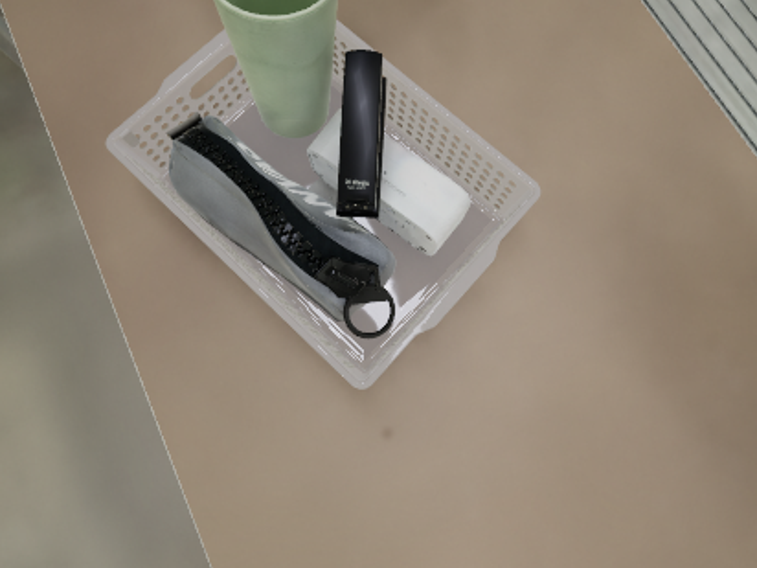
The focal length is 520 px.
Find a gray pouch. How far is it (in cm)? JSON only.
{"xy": [245, 184], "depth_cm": 37.9}
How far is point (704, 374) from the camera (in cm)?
44.9
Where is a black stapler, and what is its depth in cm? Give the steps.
Position in the image: (362, 182)
Endpoints: (357, 216), (367, 49)
Span in pixels = sqrt((367 - 357)^2 + (216 - 49)^2) = 167 px
Actual span: about 12.2 cm
Distance = focal length * actual span / span in pixels = 520 * 12.2 / 167 = 38.0 cm
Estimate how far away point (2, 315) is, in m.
1.33
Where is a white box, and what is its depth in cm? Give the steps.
Position in the image: (421, 210)
Endpoints: (382, 177), (455, 229)
Span in pixels = sqrt((455 - 382)^2 + (229 - 177)^2) = 90 px
Actual span: about 7.2 cm
Distance = focal length * actual span / span in pixels = 520 * 7.2 / 90 = 41.6 cm
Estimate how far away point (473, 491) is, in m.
0.42
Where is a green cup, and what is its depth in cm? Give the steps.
Position in the image: (289, 41)
Endpoints: (233, 46), (336, 11)
Span in pixels = sqrt((336 - 233)^2 + (46 - 11)^2) = 109 px
Actual span: about 7.7 cm
Distance = focal length * actual span / span in pixels = 520 * 7.7 / 109 = 36.7 cm
